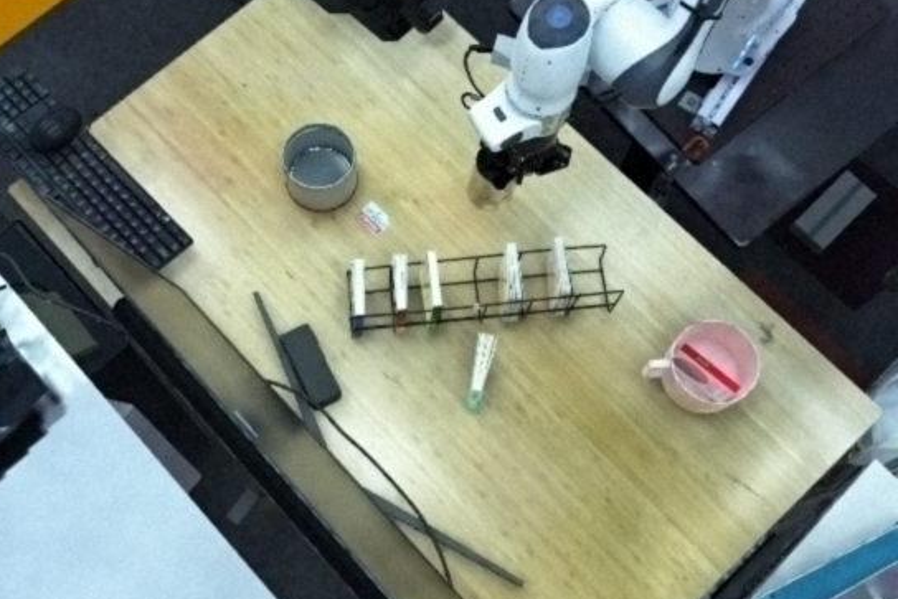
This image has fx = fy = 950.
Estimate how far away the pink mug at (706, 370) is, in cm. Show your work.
Physical size ≈ 13.8 cm
Edges: (673, 400), (746, 334)
Apparent size = √((746 - 673)² + (400 - 334)²) = 98 px
Distance from the camera = focal length · physical size / apparent size = 950 · 13.8 / 98 = 133.8 cm
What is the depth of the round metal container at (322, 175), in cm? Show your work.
Physical size ≈ 13.9 cm
Edges: (316, 122), (323, 212)
Apparent size = √((323 - 316)² + (212 - 122)²) = 90 px
Distance from the camera = focal length · physical size / apparent size = 950 · 13.9 / 90 = 146.7 cm
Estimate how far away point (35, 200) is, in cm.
154.1
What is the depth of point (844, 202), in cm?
228.9
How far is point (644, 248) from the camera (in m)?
1.496
